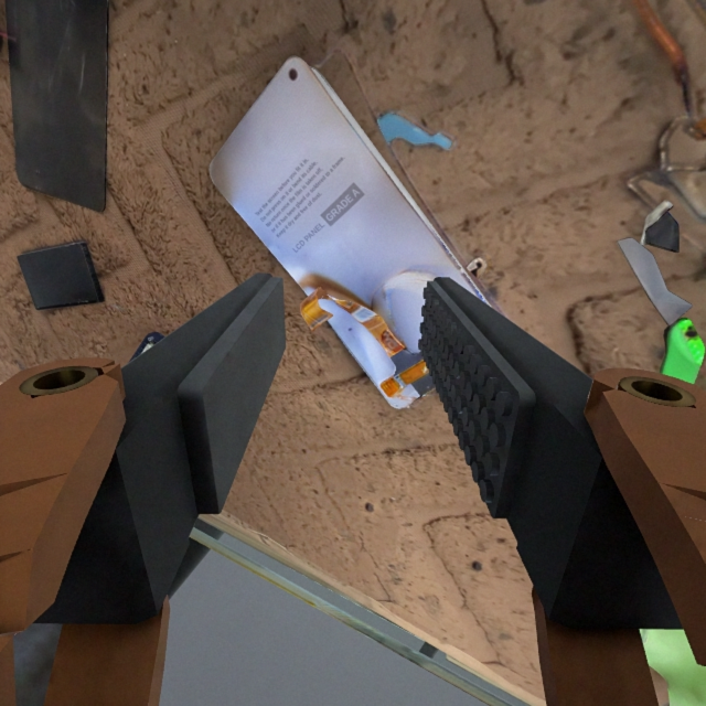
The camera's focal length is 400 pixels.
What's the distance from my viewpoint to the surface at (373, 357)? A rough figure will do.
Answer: Close to 0.22 m.
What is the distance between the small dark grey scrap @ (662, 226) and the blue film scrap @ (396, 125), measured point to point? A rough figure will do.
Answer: Close to 0.12 m.
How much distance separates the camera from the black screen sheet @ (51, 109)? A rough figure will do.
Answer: The camera is 0.24 m from the black screen sheet @ (51, 109).
